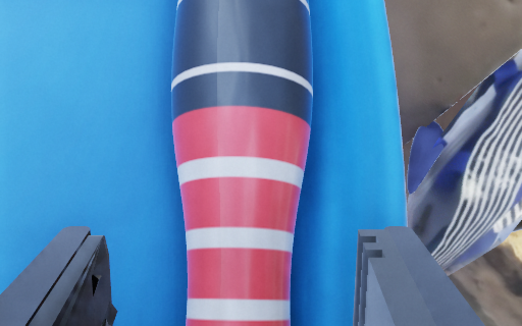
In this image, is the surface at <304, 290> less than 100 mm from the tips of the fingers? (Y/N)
Y.
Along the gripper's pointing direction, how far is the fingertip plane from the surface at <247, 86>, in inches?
1.5 in.
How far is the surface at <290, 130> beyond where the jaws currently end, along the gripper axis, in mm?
38 mm.
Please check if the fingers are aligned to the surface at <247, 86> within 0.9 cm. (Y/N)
N.
